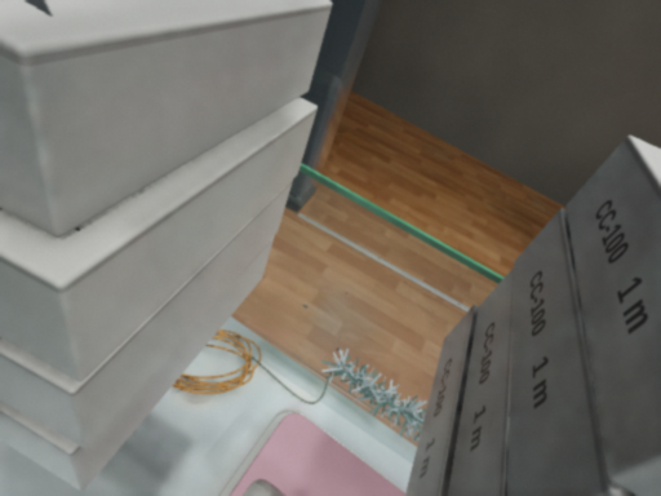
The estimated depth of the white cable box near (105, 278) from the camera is 43mm.
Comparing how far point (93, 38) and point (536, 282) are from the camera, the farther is point (536, 282).
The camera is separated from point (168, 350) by 74mm.
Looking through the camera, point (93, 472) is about 72mm away.
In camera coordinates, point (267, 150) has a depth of 72mm.
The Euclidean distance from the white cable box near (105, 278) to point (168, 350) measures 35mm.
